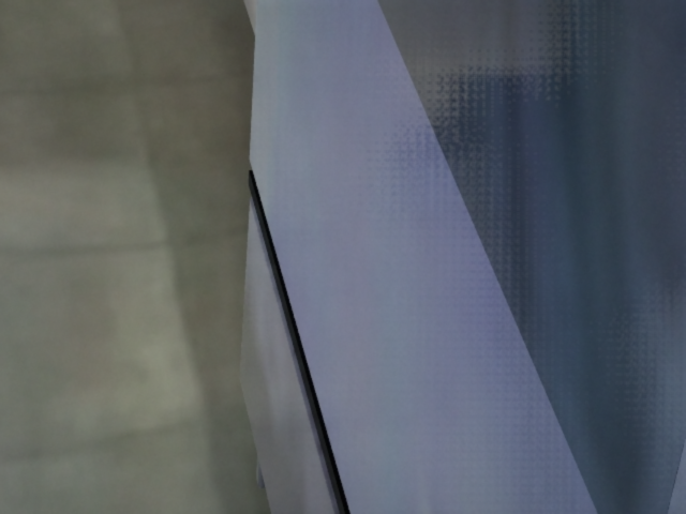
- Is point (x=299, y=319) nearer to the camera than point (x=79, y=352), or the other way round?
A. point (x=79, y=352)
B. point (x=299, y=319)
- B. point (x=299, y=319)
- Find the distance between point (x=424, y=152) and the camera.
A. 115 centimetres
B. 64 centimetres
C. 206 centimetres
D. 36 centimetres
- B. 64 centimetres
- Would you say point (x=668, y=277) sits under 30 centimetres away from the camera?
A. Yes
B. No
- B. No
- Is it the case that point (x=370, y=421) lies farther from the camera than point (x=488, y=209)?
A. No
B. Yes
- B. Yes
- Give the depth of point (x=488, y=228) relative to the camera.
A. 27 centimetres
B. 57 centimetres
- B. 57 centimetres
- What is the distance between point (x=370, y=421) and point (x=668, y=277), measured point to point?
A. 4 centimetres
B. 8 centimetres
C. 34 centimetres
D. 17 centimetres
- C. 34 centimetres
